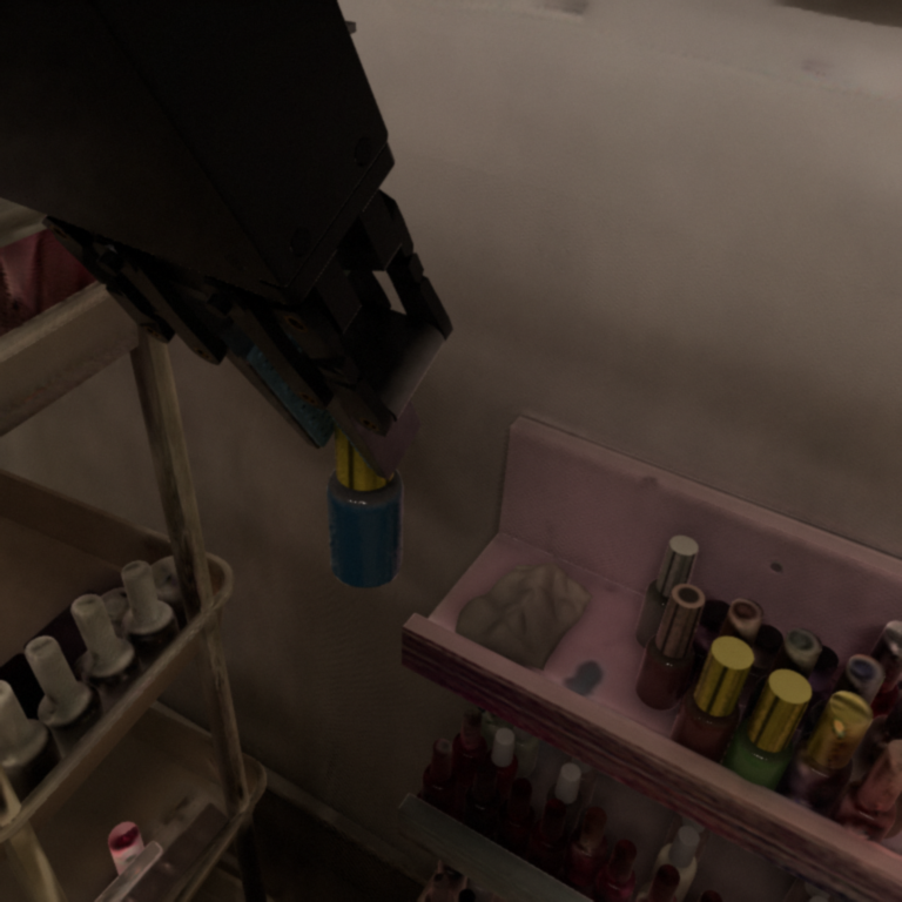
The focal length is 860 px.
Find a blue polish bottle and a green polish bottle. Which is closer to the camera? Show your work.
Blue polish bottle: pixel (370, 557), depth ≈ 32.1 cm
Green polish bottle: pixel (762, 769), depth ≈ 42.2 cm
Depths: 32.1 < 42.2
Closer: blue polish bottle
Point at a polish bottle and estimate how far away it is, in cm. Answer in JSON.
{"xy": [882, 782], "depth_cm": 39.0}
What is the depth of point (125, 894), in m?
0.699
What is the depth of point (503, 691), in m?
0.480
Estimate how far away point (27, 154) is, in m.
0.168
